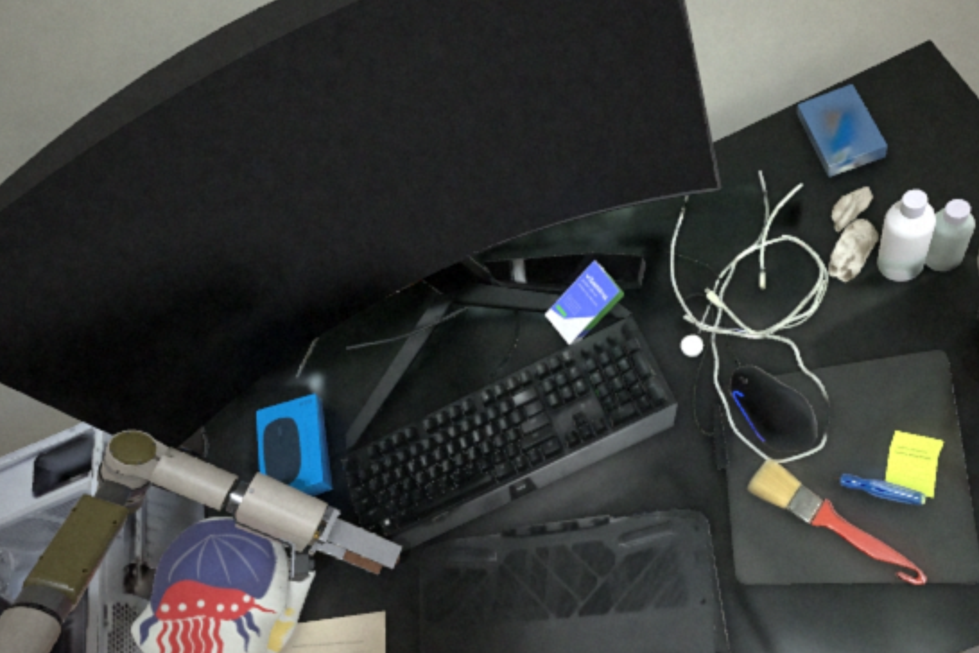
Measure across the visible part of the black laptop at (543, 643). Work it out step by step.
Actual size ≈ 35.5 cm
Endpoints: (419, 652), (726, 630)
Apparent size = √((726 - 419)² + (652 - 630)²) = 308 px
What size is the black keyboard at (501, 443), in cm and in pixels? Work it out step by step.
Actual size ≈ 43.3 cm
Endpoints: (355, 515), (657, 367)
Apparent size = √((657 - 355)² + (515 - 367)²) = 336 px
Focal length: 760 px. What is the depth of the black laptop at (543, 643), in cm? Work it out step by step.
Depth = focal length · actual size / apparent size = 760 · 35.5 / 308 = 87.6 cm
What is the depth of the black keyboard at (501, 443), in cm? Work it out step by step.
Depth = focal length · actual size / apparent size = 760 · 43.3 / 336 = 97.9 cm
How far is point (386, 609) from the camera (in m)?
0.949
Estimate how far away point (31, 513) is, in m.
1.072
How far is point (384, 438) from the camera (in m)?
1.021
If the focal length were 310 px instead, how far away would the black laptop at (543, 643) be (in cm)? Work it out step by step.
Depth = focal length · actual size / apparent size = 310 · 35.5 / 308 = 35.7 cm
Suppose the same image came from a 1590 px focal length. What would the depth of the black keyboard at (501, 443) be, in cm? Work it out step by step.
Depth = focal length · actual size / apparent size = 1590 · 43.3 / 336 = 204.9 cm
